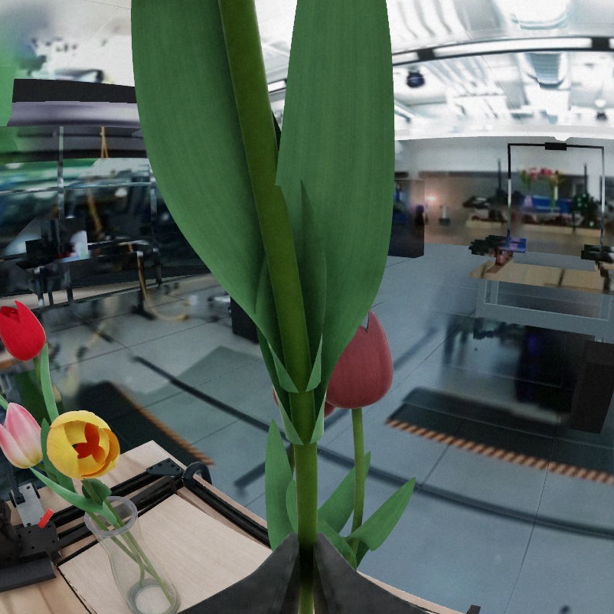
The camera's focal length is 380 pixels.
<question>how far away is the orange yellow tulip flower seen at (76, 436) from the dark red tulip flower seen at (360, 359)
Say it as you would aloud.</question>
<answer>Thirteen centimetres.</answer>
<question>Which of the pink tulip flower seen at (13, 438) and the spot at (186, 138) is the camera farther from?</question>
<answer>The pink tulip flower seen at (13, 438).</answer>
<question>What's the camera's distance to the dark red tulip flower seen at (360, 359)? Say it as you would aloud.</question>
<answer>Fifteen centimetres.</answer>
